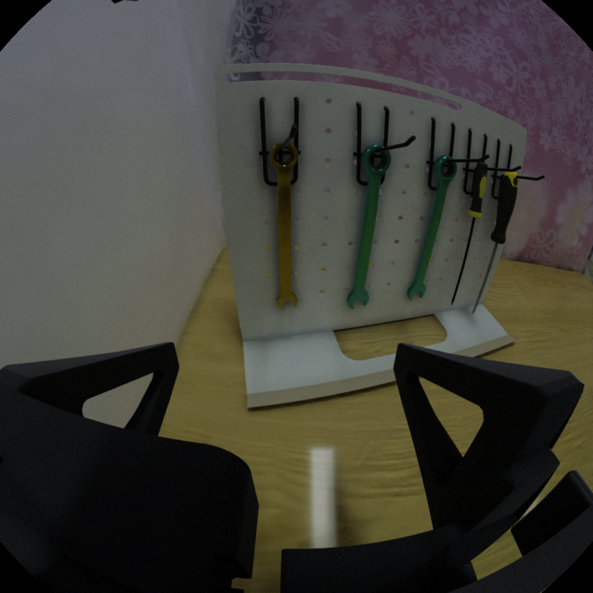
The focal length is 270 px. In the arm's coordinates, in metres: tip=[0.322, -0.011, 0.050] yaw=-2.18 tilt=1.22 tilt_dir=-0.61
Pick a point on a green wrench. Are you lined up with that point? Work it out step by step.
Green wrench: pixel (443, 186)
Going straight down, the gripper lands at: (287, 451)
Error right in the picture ≈ 0.145 m
Error up in the picture ≈ 0.162 m
Picture right, in the arm's axes = (cos(yaw), sin(yaw)) = (cos(-2.18), sin(-2.18)) = (-0.572, -0.820)
Picture up, in the arm's axes = (-sin(yaw), cos(yaw)) = (0.820, -0.572)
Move = error right · picture right + error up · picture up = 0.145 · (-0.572, -0.820) + 0.162 · (0.820, -0.572) = (0.050, -0.212) m
Target = tip + move = (0.322, -0.011) + (0.050, -0.212) = (0.372, -0.223) m
Distance to move = √(0.050² + (-0.212)²) = 0.218 m
Lined up (within 0.02 m)? 0.218 ≥ 0.02, so no
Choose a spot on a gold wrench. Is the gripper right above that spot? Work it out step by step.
Gold wrench: pixel (284, 235)
Going straight down, the gripper lands at: (287, 451)
Error right in the picture ≈ -0.006 m
Error up in the picture ≈ 0.134 m
Picture right, in the arm's axes = (cos(yaw), sin(yaw)) = (cos(-2.18), sin(-2.18)) = (-0.572, -0.820)
Picture up, in the arm's axes = (-sin(yaw), cos(yaw)) = (0.820, -0.572)
Move = error right · picture right + error up · picture up = -0.006 · (-0.572, -0.820) + 0.134 · (0.820, -0.572) = (0.113, -0.072) m
Target = tip + move = (0.322, -0.011) + (0.113, -0.072) = (0.435, -0.083) m
Distance to move = √(0.113² + (-0.072)²) = 0.134 m
Lined up (within 0.02 m)? 0.134 ≥ 0.02, so no
